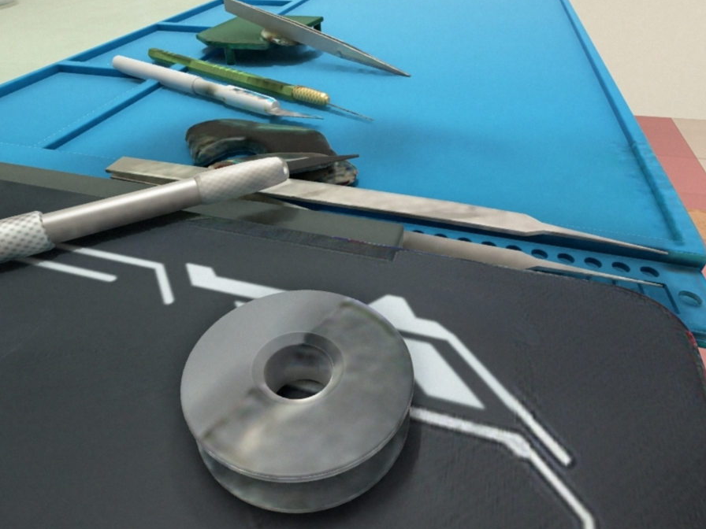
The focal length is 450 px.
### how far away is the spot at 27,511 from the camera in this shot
Maybe 5.4cm.

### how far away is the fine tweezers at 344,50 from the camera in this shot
Maybe 23.8cm.

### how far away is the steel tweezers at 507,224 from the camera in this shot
Maybe 11.0cm.

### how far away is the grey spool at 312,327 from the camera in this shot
Maybe 6.4cm.

